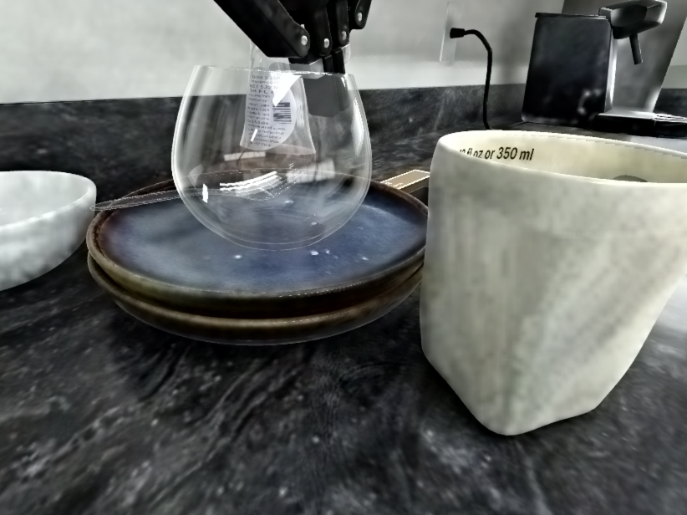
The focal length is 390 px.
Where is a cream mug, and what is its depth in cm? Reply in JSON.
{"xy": [571, 249], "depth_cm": 11.2}
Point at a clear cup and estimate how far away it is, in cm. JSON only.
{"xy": [280, 150], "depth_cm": 18.0}
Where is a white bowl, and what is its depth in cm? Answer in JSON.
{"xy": [2, 243], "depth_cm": 20.8}
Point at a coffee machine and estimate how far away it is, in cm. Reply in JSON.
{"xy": [577, 79], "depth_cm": 100.8}
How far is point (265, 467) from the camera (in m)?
0.143
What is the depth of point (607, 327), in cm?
12.7
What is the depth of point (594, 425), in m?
0.165
